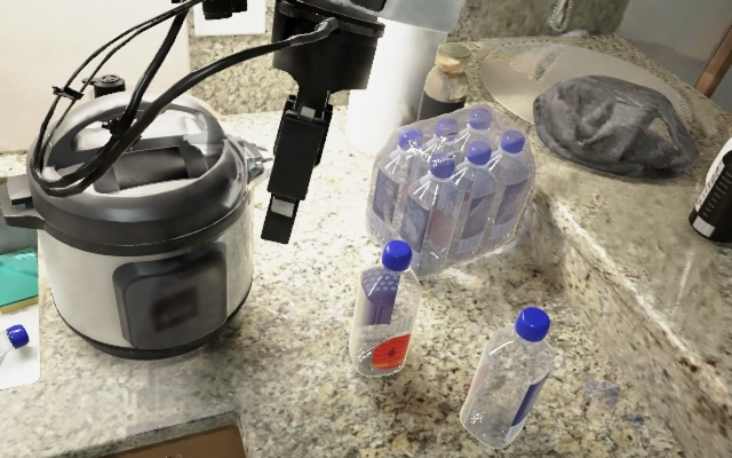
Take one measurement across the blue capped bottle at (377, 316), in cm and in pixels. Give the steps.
Actual span ≈ 7.1 cm
Endpoints: (353, 313), (414, 323)
Span in the image = √((414 - 353)² + (323 - 313)²) = 62 px
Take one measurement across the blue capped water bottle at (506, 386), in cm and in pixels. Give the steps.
Actual span ≈ 6.7 cm
Endpoints: (476, 371), (535, 401)
Span in the image = √((535 - 476)² + (401 - 371)²) = 66 px
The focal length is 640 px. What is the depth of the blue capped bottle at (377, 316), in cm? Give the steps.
Depth = focal length × actual span / span in the image = 640 × 7.1 / 62 = 73.3 cm
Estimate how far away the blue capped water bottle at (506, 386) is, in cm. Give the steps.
Depth = focal length × actual span / span in the image = 640 × 6.7 / 66 = 65.0 cm
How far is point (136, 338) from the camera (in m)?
0.67
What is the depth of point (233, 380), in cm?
73.5
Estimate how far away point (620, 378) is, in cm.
80.8
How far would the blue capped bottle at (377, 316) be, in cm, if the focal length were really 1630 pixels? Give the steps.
Depth = focal length × actual span / span in the image = 1630 × 7.1 / 62 = 186.7 cm
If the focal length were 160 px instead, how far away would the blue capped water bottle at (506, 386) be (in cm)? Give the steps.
Depth = focal length × actual span / span in the image = 160 × 6.7 / 66 = 16.2 cm
